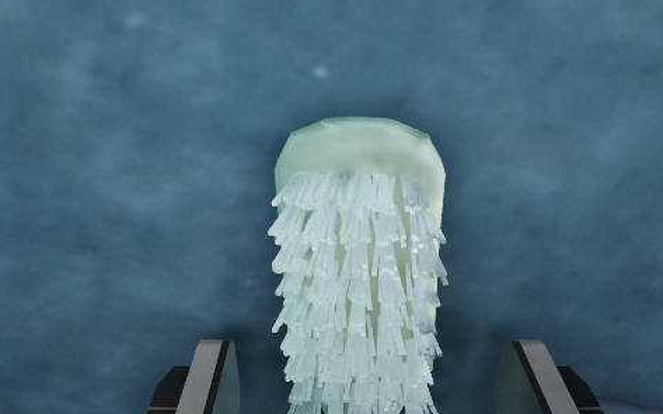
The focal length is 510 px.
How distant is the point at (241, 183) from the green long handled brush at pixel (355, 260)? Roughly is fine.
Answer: 3 cm
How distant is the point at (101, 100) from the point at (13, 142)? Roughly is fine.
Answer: 2 cm
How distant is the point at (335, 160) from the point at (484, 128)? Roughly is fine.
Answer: 3 cm
